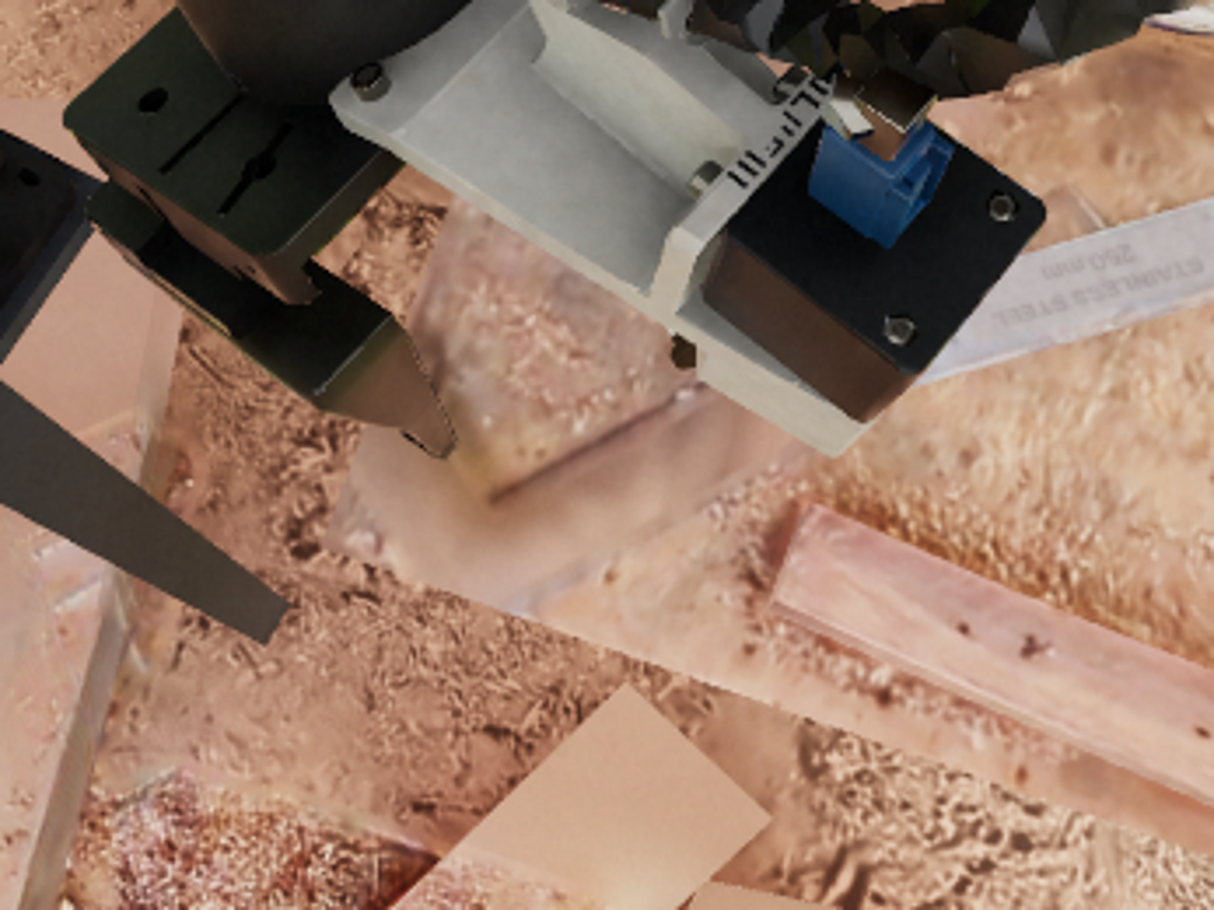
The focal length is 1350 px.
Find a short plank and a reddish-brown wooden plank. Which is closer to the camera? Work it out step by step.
Short plank: at (589, 883), depth ≈ 111.8 cm
Reddish-brown wooden plank: at (1152, 708), depth ≈ 45.1 cm
Compare the depths: 45.1 < 111.8
Closer to the camera: reddish-brown wooden plank
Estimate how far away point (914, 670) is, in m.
0.465
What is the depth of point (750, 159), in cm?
16.9
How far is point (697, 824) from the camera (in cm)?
113.1
